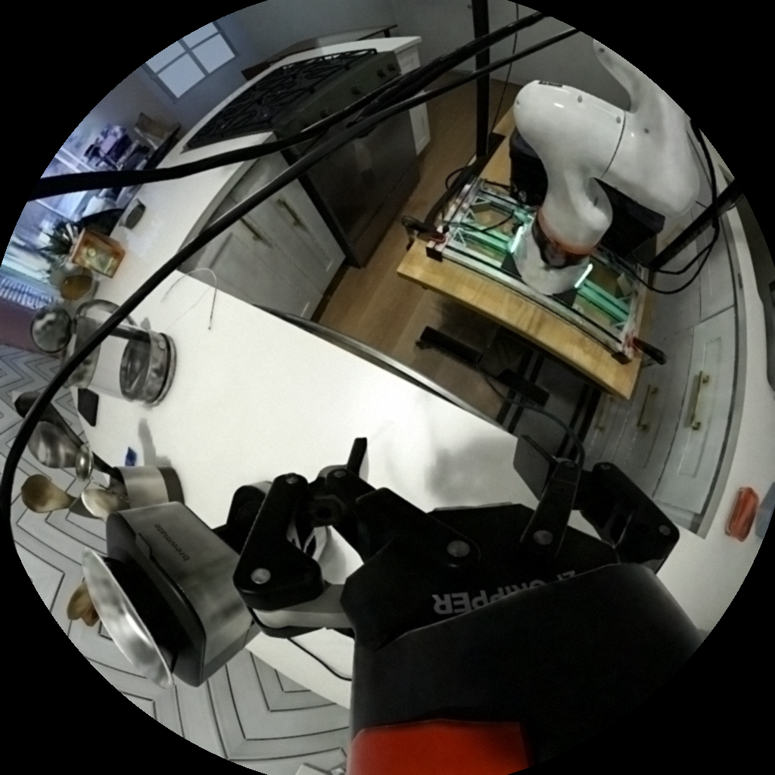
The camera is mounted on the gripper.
Give the up/down error between the gripper's forward axis and the point at 404,471, measured in the wrist camera view. (in centimeters) Just the number. Use signs: + is down. 11.6
How far ahead of the fingertips, along the approach axis, is the teal cable at 556,418 in centimeters? Just the number. 27.7
L/R offset to the teal cable at 556,418 from the tips in centimeters? Just the number. Positive means right. 27.5
Robot, how far forward along the approach axis is the point at 404,471 from your fingertips in centimeters? Just the number. 15.7
